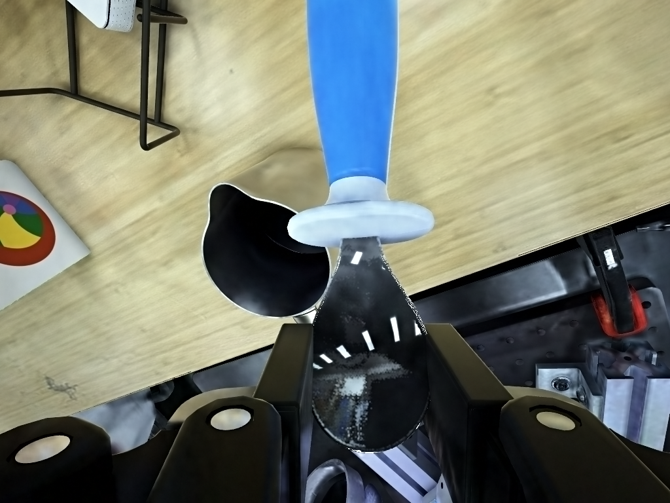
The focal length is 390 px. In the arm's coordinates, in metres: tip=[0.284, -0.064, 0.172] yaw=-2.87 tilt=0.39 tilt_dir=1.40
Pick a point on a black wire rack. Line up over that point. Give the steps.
Black wire rack: pixel (163, 19)
Where the gripper would land: (395, 166)
Offset right in the picture ≈ -0.123 m
Offset up in the picture ≈ 0.079 m
Picture right, in the arm's axes = (cos(yaw), sin(yaw)) = (cos(-2.87), sin(-2.87)) = (-0.963, -0.268)
Picture up, in the arm's axes = (-sin(yaw), cos(yaw)) = (0.268, -0.963)
Move = offset right · picture right + offset up · picture up = -0.123 · (-0.963, -0.268) + 0.079 · (0.268, -0.963) = (0.140, -0.043) m
New position = tip + move = (0.284, -0.064) + (0.140, -0.043) = (0.424, -0.107) m
Length of the move = √(0.140² + (-0.043)²) = 0.146 m
Lined up to begin with (within 0.02 m)? 0.146 ≥ 0.02, so no
